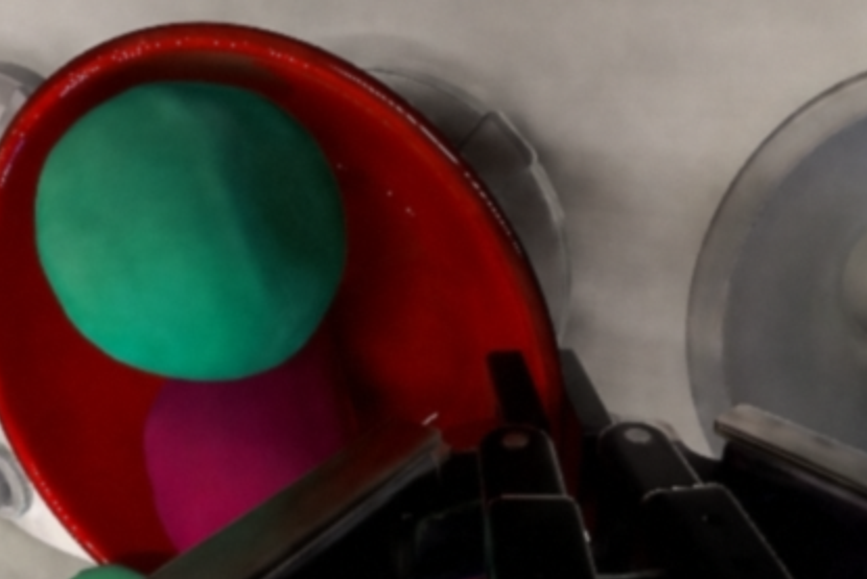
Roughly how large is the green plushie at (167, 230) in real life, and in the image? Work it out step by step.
Real size ≈ 6.6 cm
Edges: (35, 230), (346, 230)
Size in the image = 346 − 35 = 311 px
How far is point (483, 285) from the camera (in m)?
0.183
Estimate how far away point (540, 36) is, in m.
0.209
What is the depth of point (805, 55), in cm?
18.3
